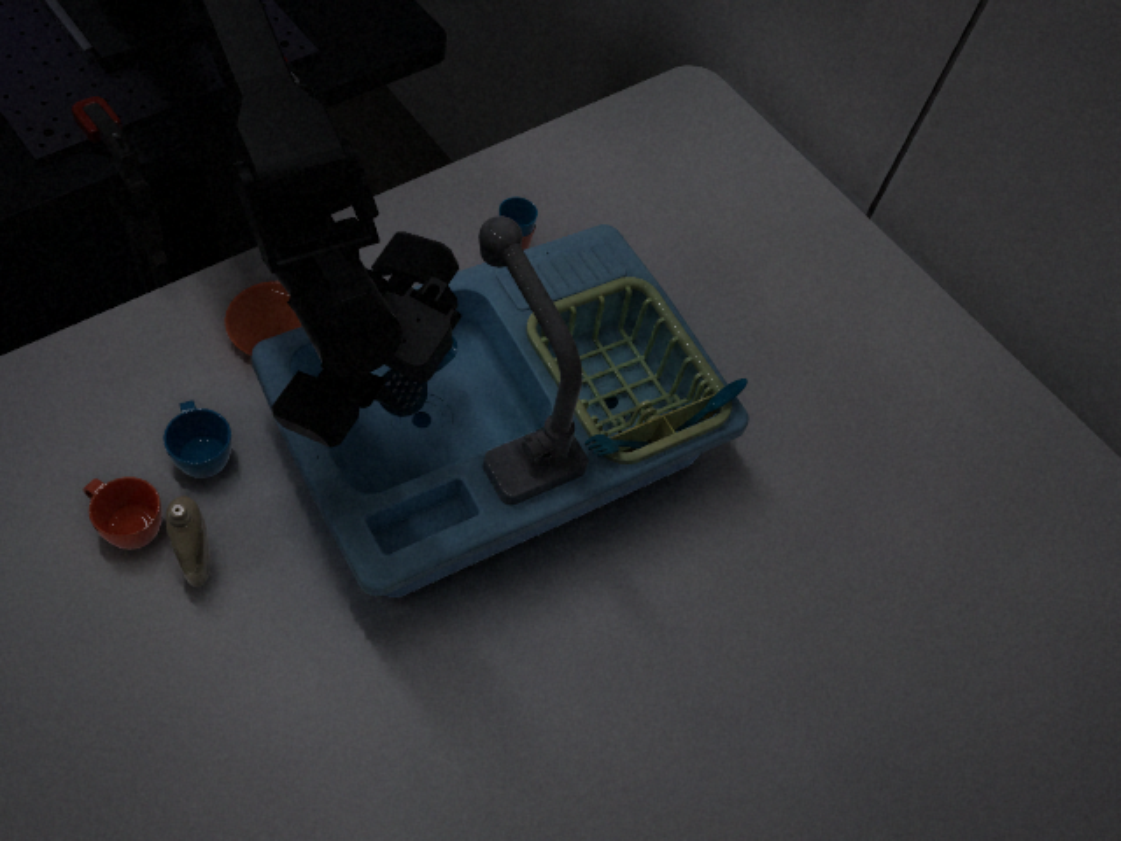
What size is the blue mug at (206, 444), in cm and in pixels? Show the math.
Real size ≈ 6.1 cm
Opposite edges: (167, 425), (229, 456)
Apparent size = √((229 - 167)² + (456 - 425)²) = 69 px
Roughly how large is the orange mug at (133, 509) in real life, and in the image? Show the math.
Real size ≈ 5.9 cm
Opposite edges: (89, 518), (160, 504)
Apparent size = √((160 - 89)² + (518 - 504)²) = 72 px
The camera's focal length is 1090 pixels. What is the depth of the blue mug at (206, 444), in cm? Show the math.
Distance from the camera = focal length × real size / apparent size = 1090 × 6.1 / 69 = 96.4 cm
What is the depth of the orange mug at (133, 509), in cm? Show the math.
Distance from the camera = focal length × real size / apparent size = 1090 × 5.9 / 72 = 89.3 cm
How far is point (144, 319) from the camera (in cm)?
108.5
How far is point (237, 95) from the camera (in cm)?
71.3
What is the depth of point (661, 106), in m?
1.352
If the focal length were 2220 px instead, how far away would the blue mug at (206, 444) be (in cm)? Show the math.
Distance from the camera = focal length × real size / apparent size = 2220 × 6.1 / 69 = 196.3 cm
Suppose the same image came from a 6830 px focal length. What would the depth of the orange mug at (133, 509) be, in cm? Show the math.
Distance from the camera = focal length × real size / apparent size = 6830 × 5.9 / 72 = 559.7 cm
